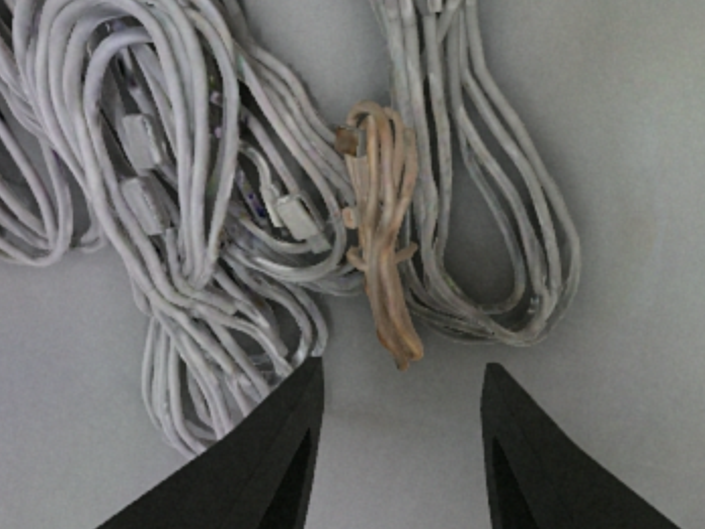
the spot at pixel (677, 39) camera range: 0.121 metres
viewer distance to the orange-beige cable @ (365, 179): 0.138 metres
the spot at pixel (242, 355) depth (from camera): 0.171 metres
the spot at pixel (284, 114) distance from the orange-beige cable @ (365, 179): 0.030 metres
